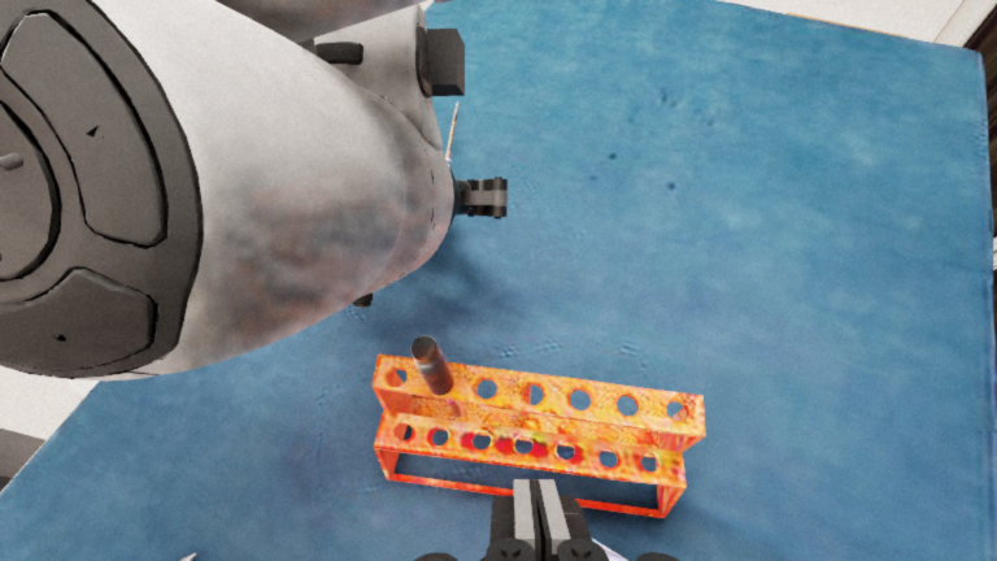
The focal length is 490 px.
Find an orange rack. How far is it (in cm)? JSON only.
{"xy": [484, 414], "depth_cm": 34.7}
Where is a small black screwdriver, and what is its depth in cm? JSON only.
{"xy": [427, 356], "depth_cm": 22.7}
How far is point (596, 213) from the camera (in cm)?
43.5
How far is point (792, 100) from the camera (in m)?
0.494
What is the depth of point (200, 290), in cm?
8.2
